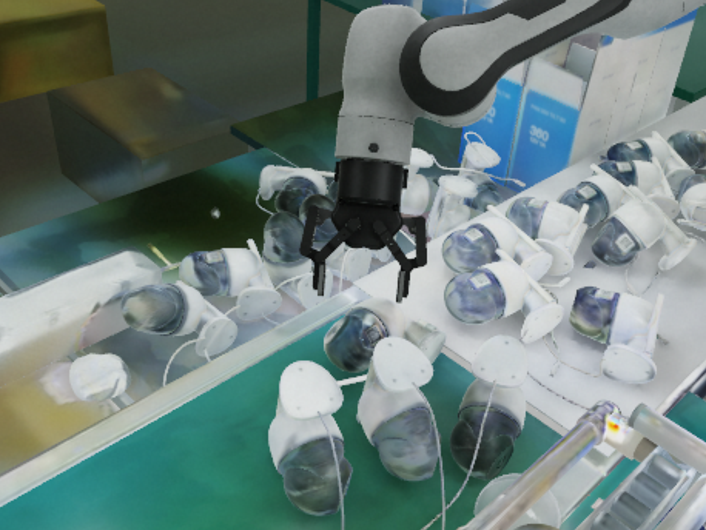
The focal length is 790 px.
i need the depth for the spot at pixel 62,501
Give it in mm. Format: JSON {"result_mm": 985}
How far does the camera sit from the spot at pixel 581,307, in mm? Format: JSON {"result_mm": 1182}
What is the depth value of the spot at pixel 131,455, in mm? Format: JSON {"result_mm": 1043}
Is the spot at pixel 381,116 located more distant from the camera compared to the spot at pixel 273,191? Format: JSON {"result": false}
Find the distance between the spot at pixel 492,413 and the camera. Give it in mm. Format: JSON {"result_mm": 1006}
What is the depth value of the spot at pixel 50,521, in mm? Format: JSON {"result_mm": 962}
